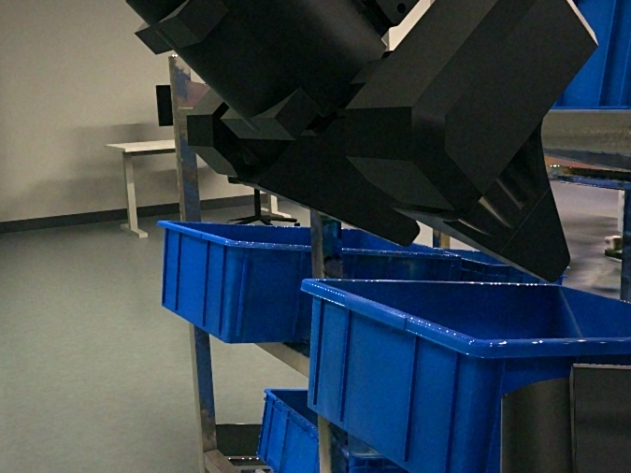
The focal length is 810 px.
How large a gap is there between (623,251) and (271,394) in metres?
0.83

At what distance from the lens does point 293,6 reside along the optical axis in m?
0.24

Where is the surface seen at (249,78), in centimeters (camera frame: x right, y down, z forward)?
(-2.0, -4.8, 24.8)

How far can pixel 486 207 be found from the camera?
23.9 centimetres

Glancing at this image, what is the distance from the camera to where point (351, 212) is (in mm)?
341

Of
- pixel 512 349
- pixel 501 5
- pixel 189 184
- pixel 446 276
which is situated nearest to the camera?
pixel 501 5

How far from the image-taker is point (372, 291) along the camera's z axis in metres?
1.12

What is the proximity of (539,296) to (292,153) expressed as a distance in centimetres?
102.8

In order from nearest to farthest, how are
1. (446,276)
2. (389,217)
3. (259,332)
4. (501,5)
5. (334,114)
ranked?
(501,5) < (334,114) < (389,217) < (259,332) < (446,276)

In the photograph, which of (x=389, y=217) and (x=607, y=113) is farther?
(x=607, y=113)

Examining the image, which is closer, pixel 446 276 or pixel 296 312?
pixel 296 312

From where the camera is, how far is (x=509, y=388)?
0.82 meters

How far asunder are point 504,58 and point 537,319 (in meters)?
1.15

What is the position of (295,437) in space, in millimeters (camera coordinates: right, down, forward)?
(-43, 438, 1757)

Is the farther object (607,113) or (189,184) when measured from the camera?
(189,184)

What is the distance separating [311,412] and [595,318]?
90.1 centimetres

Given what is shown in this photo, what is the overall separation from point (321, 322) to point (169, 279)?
632 mm

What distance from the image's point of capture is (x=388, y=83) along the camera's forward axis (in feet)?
0.69

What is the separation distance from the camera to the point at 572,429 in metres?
0.22

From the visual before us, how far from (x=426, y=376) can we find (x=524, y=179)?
0.64m

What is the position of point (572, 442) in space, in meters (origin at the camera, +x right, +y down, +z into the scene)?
(0.070, 0.056, 0.220)

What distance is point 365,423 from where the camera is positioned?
962 millimetres

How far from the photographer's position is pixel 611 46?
35.19 inches
